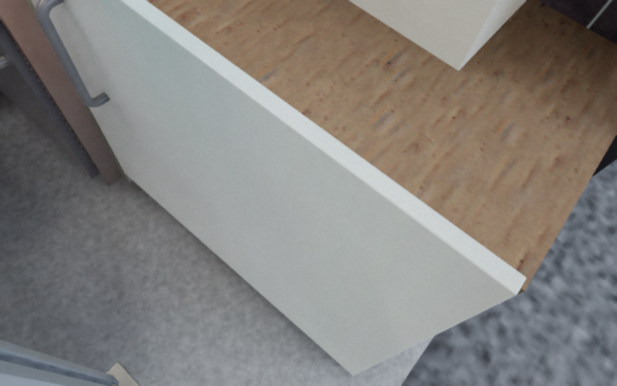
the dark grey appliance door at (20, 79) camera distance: 19 inches
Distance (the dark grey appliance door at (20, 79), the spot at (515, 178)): 21 inches
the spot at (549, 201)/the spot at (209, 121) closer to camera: the spot at (549, 201)
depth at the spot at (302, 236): 14 inches
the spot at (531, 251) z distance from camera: 9 inches
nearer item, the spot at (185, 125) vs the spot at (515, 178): the spot at (515, 178)
